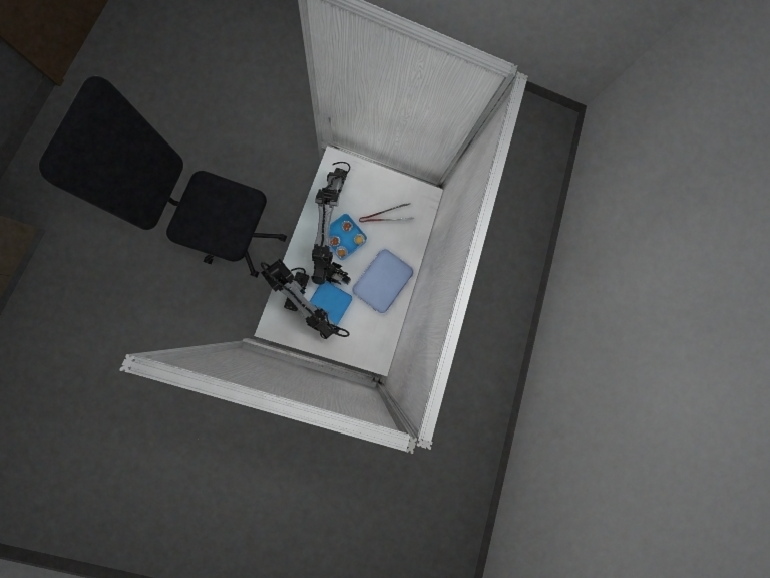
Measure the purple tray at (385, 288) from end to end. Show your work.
True size ≈ 31.5 cm
Edges: (366, 303), (400, 258)
Apparent size = √((400 - 366)² + (303 - 258)²) = 56 px
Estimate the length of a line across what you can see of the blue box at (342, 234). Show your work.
True size ≈ 19.3 cm
Edges: (332, 222), (355, 250)
Apparent size = √((355 - 332)² + (250 - 222)²) = 36 px
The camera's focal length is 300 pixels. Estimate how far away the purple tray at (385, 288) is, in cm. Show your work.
Depth = focal length · true size / apparent size = 300 · 31.5 / 56 = 168.8 cm
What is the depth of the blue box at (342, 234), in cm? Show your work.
Depth = focal length · true size / apparent size = 300 · 19.3 / 36 = 160.8 cm
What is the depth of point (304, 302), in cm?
118.6
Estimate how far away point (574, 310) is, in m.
2.080
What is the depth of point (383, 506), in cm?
215.4
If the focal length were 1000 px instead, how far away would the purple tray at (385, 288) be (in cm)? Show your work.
Depth = focal length · true size / apparent size = 1000 · 31.5 / 56 = 562.5 cm
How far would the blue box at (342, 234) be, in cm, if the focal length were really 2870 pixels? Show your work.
Depth = focal length · true size / apparent size = 2870 · 19.3 / 36 = 1538.6 cm
